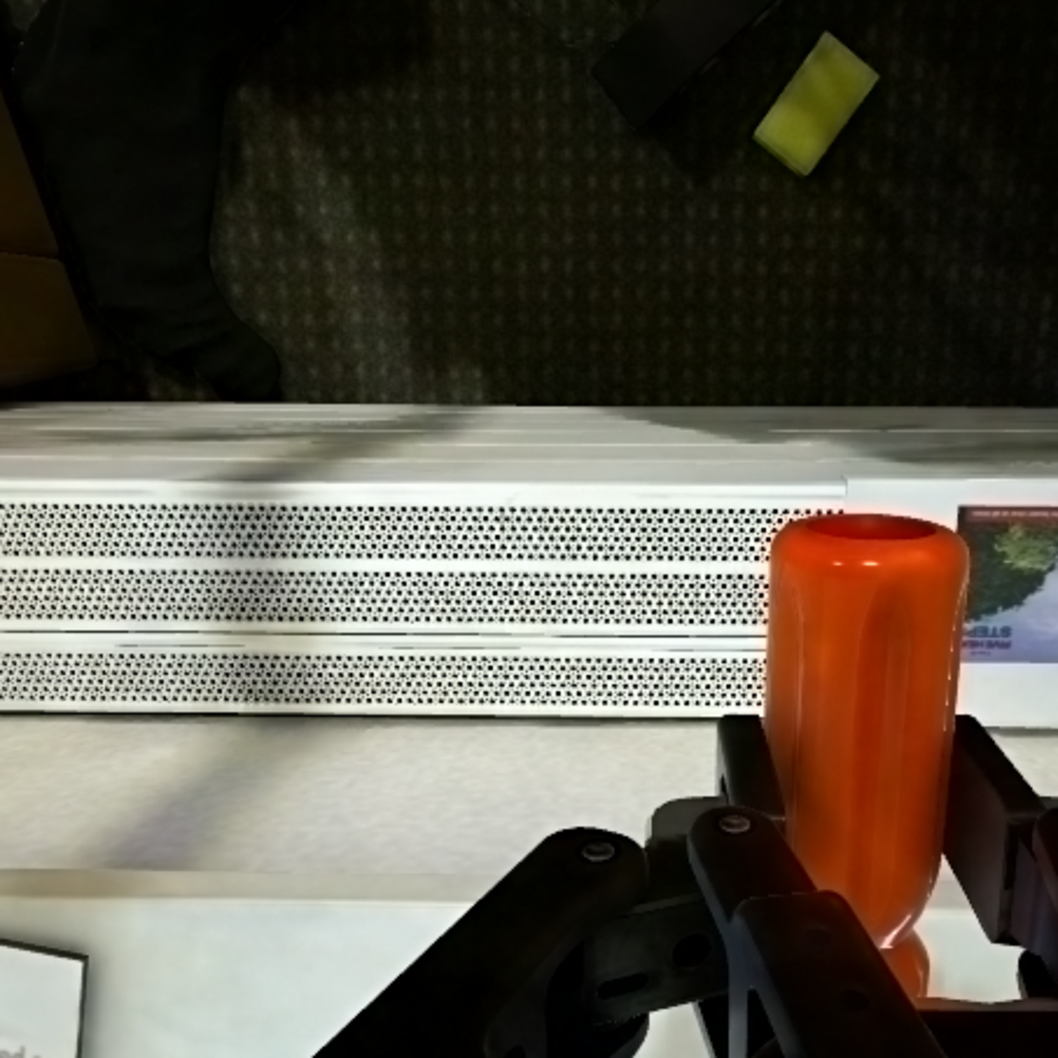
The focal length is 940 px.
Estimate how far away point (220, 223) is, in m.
0.984
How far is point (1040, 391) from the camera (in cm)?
101.4
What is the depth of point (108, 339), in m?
1.004
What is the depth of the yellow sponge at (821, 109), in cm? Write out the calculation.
Actual size ≈ 6.7 cm
Opposite edges: (787, 85), (843, 125)
Size in pixels = √((843 - 787)² + (125 - 85)²) = 69 px
Depth = focal length × actual size / size in pixels = 940 × 6.7 / 69 = 91.3 cm
